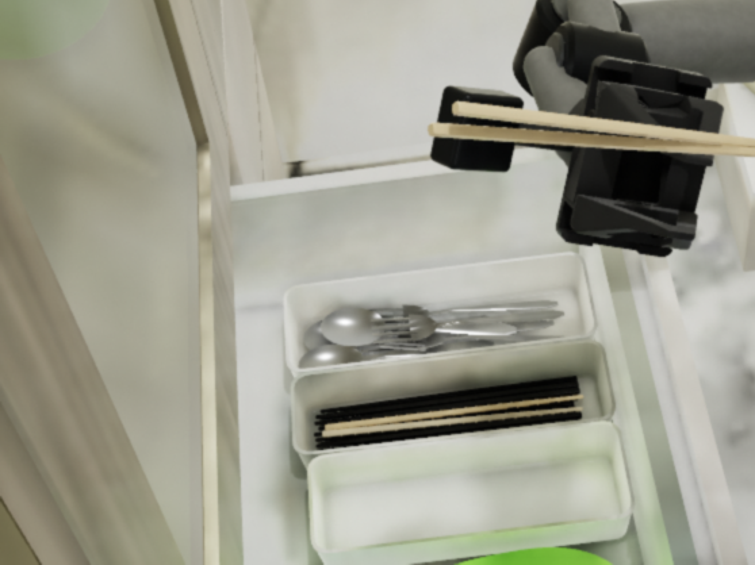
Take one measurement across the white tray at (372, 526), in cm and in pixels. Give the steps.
Actual size ≈ 27.1 cm
Edges: (310, 516), (630, 477)
Size in the image = √((630 − 310)² + (516 − 477)²) = 322 px
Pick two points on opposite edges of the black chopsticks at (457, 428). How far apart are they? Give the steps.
Actual size ≈ 23.2 cm
Edges: (315, 446), (578, 414)
Size in the image = √((578 − 315)² + (446 − 414)²) = 265 px
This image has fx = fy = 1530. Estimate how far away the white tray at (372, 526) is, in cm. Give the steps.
Depth = focal length × actual size ÷ size in the image = 1530 × 27.1 ÷ 322 = 128.8 cm
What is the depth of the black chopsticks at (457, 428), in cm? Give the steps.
Depth = focal length × actual size ÷ size in the image = 1530 × 23.2 ÷ 265 = 133.9 cm
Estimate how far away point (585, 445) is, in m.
1.31
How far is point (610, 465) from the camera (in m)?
1.32
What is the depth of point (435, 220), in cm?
138.7
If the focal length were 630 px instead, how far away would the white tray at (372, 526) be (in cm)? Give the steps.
Depth = focal length × actual size ÷ size in the image = 630 × 27.1 ÷ 322 = 53.0 cm
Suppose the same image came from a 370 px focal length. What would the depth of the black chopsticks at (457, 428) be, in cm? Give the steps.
Depth = focal length × actual size ÷ size in the image = 370 × 23.2 ÷ 265 = 32.4 cm
